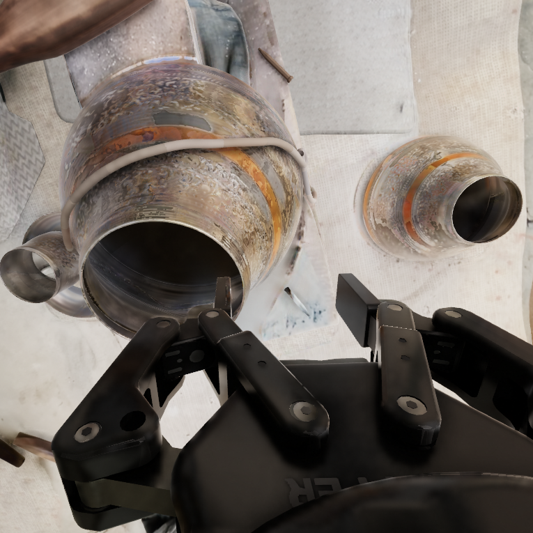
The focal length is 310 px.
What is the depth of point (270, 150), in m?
0.254
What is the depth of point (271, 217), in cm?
25.0
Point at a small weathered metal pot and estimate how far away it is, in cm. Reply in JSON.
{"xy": [439, 219], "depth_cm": 52.2}
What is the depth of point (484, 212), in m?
0.648
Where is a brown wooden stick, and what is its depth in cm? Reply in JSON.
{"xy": [26, 444], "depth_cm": 83.0}
